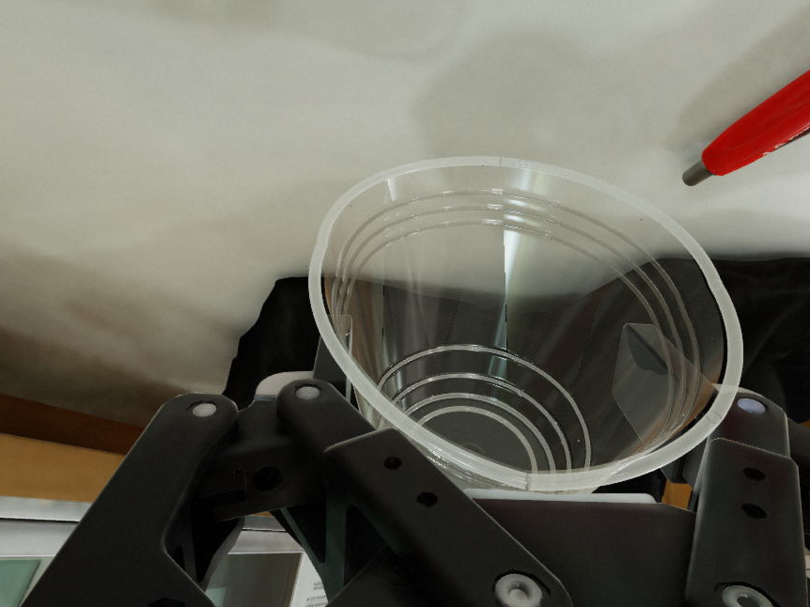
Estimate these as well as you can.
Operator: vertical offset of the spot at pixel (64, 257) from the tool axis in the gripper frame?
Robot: 0.014 meters down
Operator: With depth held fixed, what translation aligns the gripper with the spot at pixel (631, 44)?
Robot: 0.036 meters right / 0.076 meters up
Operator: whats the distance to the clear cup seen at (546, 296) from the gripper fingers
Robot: 0.026 meters
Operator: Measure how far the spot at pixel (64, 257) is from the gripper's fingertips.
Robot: 0.202 meters
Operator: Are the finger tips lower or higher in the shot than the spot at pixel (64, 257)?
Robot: lower
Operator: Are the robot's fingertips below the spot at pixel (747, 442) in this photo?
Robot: no
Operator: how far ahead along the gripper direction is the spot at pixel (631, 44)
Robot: 0.015 meters
